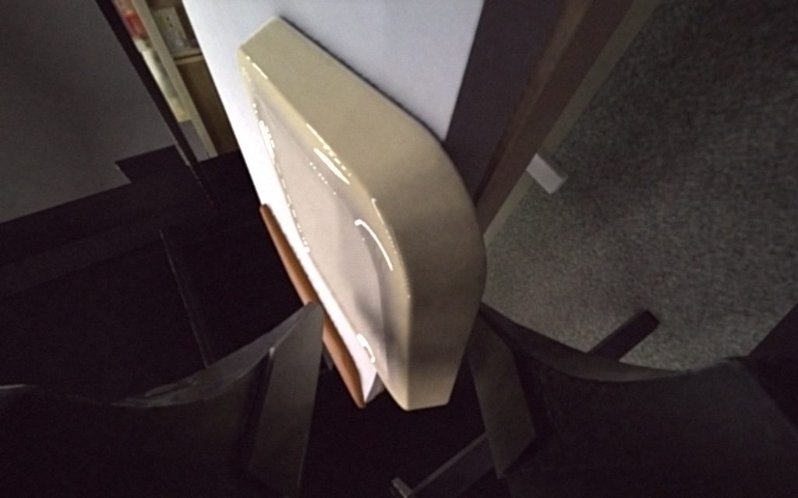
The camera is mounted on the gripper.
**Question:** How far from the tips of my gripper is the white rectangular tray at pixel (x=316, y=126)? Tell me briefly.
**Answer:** About 7.6 centimetres.

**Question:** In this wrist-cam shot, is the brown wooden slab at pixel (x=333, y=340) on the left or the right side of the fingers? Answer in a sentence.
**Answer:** For the brown wooden slab at pixel (x=333, y=340), it's left.

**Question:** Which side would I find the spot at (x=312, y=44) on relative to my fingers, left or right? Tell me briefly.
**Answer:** Left, that's it.

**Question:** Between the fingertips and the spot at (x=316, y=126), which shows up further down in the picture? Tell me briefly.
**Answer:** The fingertips are further down in the picture.

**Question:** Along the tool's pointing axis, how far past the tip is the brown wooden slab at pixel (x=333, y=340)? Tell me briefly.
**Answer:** About 15.2 centimetres, forward only.

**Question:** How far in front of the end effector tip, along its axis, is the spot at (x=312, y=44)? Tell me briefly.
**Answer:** Looks like 4.3 centimetres.

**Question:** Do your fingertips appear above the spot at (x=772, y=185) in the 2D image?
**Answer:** No.

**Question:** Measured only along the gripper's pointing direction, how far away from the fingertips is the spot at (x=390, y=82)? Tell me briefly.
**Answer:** About 0.5 centimetres.

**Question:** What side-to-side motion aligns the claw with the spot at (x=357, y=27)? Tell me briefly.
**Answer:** Probably 0.6 centimetres left.

